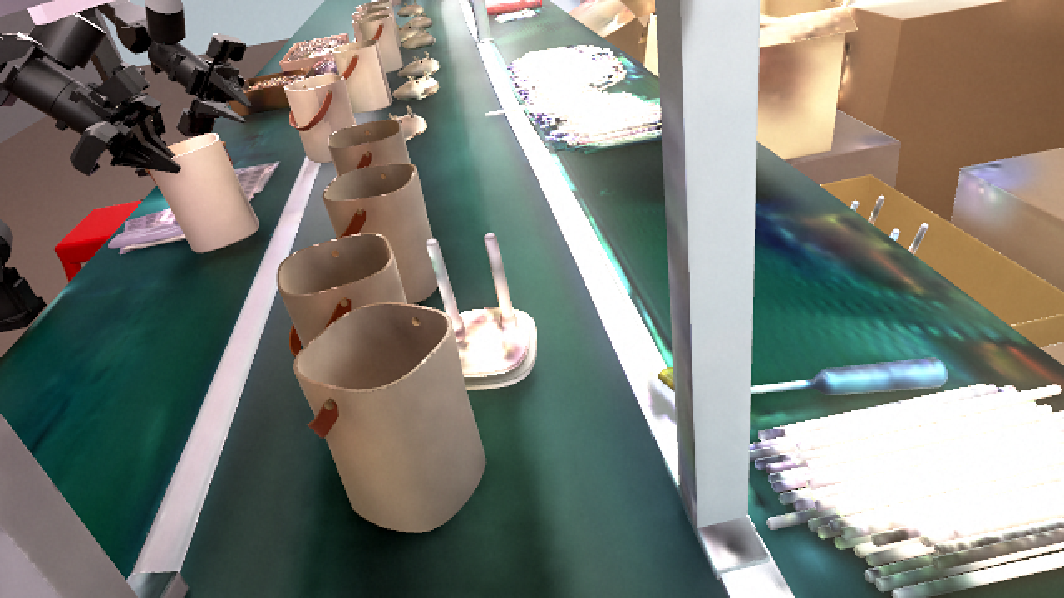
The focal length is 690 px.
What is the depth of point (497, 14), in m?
2.549
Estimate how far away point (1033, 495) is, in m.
0.457
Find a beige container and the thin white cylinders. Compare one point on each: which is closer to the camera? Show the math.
Beige container: at (203, 211), depth ~ 97.9 cm
Thin white cylinders: at (571, 118), depth ~ 128.0 cm
Compare the depths: 97.9 < 128.0
Answer: beige container
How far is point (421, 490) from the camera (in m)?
0.503
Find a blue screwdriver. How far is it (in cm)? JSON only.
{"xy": [853, 382], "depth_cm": 57.0}
